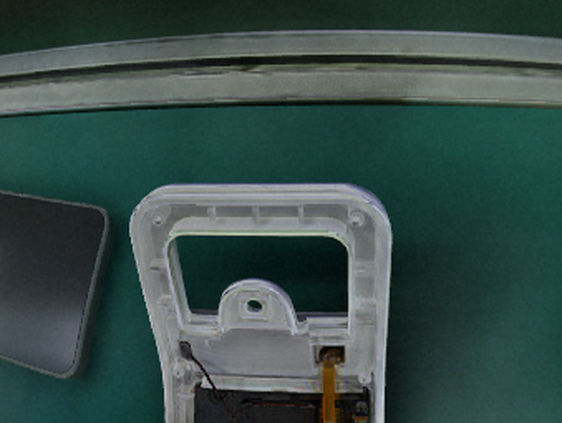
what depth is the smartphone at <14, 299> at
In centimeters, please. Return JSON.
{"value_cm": 19.1}
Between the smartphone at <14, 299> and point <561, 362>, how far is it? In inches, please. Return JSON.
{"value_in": 8.7}
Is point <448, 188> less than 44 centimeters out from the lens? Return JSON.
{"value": true}
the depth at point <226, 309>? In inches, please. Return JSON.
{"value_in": 5.6}
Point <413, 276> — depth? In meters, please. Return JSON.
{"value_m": 0.184}
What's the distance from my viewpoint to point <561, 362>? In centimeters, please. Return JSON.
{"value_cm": 16.4}
